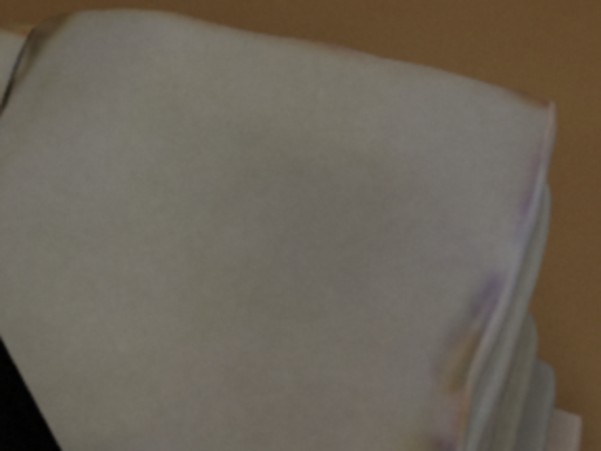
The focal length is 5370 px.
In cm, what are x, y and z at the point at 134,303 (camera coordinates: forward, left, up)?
(133.9, 4.1, -2.0)

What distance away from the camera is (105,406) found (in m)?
1.318

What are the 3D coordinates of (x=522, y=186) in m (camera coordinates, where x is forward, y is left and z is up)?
(1.352, -0.056, 0.010)

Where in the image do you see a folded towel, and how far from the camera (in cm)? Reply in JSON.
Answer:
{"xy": [309, 195], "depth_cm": 135.9}

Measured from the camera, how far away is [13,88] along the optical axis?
1380 millimetres

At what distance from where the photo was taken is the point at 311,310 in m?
1.337

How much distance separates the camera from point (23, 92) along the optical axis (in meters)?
1.378

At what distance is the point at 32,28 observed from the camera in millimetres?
1398

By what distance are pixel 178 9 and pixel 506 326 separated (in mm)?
214

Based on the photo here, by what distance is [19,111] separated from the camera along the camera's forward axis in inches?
54.08

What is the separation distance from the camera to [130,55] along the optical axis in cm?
138.3

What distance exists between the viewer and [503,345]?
4.401ft

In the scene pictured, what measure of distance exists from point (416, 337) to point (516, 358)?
6.6 cm
